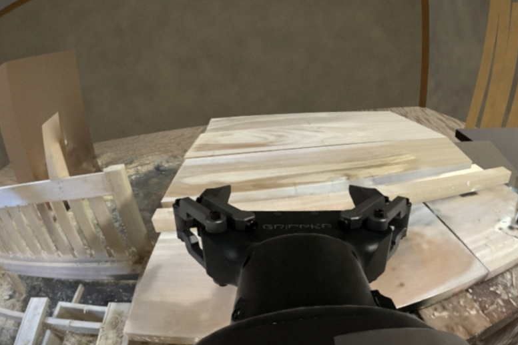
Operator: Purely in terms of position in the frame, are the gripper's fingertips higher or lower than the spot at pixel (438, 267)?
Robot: In the frame, the gripper's fingertips appear higher than the spot at pixel (438, 267).
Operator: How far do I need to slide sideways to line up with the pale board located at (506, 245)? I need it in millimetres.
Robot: Approximately 380 mm right.
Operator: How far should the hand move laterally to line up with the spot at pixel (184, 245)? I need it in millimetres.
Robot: Probably 171 mm left.
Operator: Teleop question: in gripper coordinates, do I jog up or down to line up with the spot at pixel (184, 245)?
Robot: In the gripper's frame, the vertical direction toward the spot at pixel (184, 245) is down.
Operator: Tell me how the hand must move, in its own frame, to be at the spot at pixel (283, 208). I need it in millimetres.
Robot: Approximately 4 mm left, 104 mm down and 192 mm forward.
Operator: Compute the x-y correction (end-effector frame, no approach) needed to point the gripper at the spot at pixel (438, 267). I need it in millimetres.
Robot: Shift it 223 mm right and 153 mm down.
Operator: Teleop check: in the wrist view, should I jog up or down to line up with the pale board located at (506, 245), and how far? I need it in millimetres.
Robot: Shift 144 mm down to line up.
